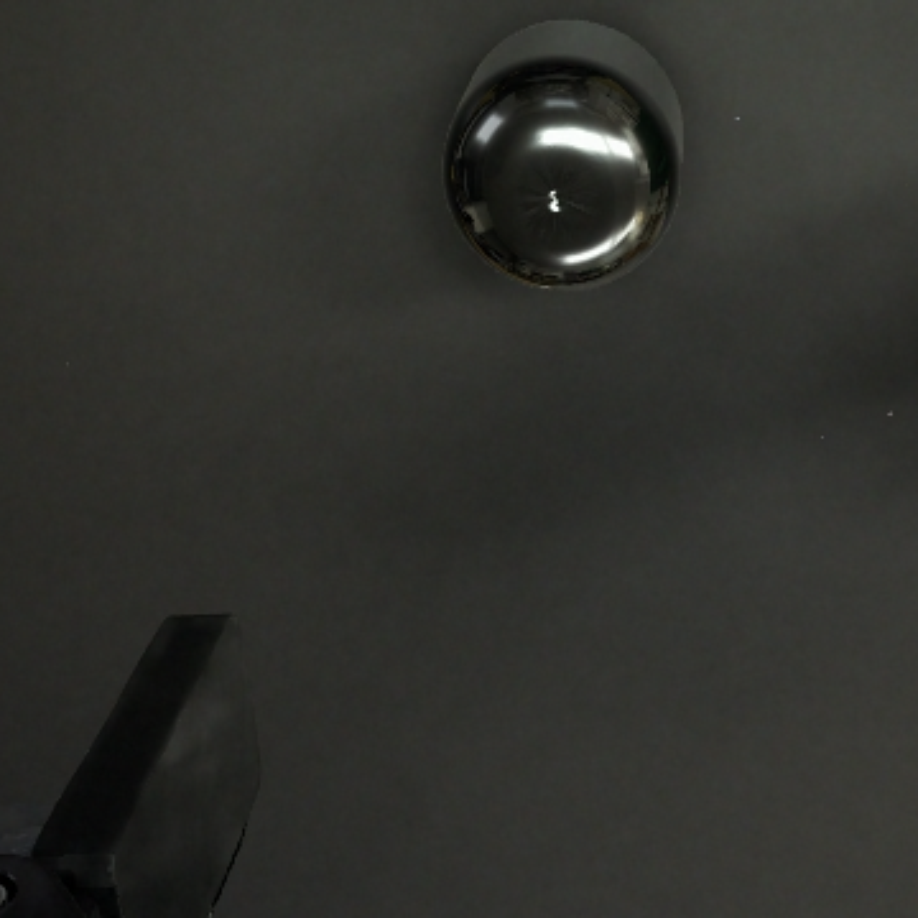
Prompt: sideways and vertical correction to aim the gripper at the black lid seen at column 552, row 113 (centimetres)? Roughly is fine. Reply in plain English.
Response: Centering the claw on the black lid seen at column 552, row 113 means moving it 3 centimetres to the left and 1 centimetre up.

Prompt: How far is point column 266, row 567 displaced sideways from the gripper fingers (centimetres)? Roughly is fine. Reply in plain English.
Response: The side offset from the fingertips to point column 266, row 567 works out to 11 centimetres to the left.

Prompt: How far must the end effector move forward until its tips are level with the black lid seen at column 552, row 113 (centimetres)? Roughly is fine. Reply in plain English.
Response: The approach-axis offset between the TCP and the black lid seen at column 552, row 113 is 17 centimetres.

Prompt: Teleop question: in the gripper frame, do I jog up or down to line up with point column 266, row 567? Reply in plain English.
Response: For pointing at point column 266, row 567, the required vertical shift in the tool frame is down.

